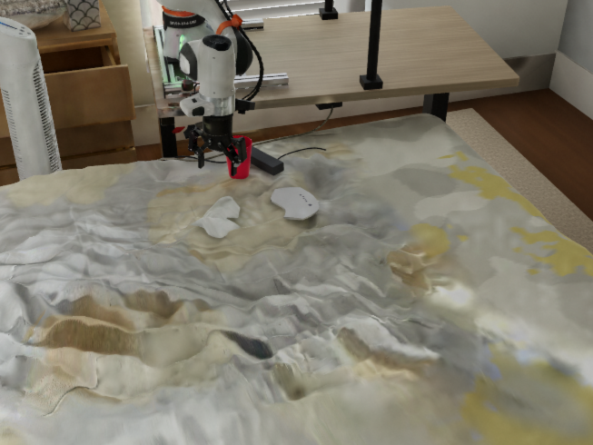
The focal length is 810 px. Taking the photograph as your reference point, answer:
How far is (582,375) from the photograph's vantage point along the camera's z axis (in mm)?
1676

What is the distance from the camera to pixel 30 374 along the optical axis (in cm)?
172.4

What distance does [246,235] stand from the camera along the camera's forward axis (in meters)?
2.062

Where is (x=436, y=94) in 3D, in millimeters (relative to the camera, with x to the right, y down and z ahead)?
(502, -458, 2910)

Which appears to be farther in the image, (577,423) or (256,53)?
(256,53)

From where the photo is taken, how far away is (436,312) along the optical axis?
6.045 ft

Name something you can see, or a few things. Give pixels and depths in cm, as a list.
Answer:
- white napkin (226,207): 212.6 cm
- white tower fan (23,74): 242.3 cm
- scale patterned tissue box (86,17): 290.3 cm
- flat curved plate (300,204): 217.4 cm
- black power brick (259,161): 229.7 cm

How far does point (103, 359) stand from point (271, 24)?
162.7 centimetres

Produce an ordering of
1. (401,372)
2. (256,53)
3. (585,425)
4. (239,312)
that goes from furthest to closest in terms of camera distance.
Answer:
(256,53), (239,312), (401,372), (585,425)

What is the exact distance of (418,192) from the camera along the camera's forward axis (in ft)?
7.444

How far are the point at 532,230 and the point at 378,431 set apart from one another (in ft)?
2.713

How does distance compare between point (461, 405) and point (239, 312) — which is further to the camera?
point (239, 312)

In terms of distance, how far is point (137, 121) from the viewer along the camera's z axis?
12.144 ft

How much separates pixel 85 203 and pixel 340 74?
0.947 meters

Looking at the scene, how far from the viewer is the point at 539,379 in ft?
5.493

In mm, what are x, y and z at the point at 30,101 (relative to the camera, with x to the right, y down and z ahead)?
(-813, -371, 2476)

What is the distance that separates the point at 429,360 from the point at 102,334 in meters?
0.712

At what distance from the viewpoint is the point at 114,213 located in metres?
2.138
